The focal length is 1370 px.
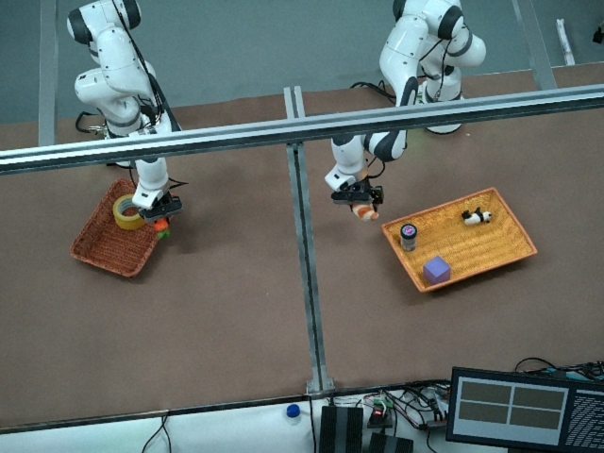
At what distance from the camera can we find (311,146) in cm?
459.4

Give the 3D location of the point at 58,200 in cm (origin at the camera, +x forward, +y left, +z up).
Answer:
(451.1, 80.2, 8.6)

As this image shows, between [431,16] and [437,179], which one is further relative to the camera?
[437,179]

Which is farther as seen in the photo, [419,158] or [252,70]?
[252,70]

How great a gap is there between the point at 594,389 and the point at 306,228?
0.87 metres

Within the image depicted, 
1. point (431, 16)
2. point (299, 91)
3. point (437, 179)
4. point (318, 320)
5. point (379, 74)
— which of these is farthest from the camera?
point (379, 74)

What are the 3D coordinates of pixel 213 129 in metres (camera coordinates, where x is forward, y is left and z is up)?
(3.109, 0.201, 0.220)

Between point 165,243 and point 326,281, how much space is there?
0.54 meters

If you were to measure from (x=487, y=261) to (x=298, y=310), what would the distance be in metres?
0.61

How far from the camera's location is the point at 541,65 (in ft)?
10.42

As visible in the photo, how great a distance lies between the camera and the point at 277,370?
4.07 metres

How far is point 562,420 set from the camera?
3651 mm

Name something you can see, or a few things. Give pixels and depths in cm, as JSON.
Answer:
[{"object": "reddish brown basket", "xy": [132, 265], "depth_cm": 432.1}, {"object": "yellow tape roll", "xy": [132, 223], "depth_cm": 438.1}]

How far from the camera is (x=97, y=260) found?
4.33 m

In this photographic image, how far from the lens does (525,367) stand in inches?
158.78

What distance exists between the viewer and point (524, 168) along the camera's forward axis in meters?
4.49

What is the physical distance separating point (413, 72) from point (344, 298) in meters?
0.74

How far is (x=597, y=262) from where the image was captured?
4.25 m
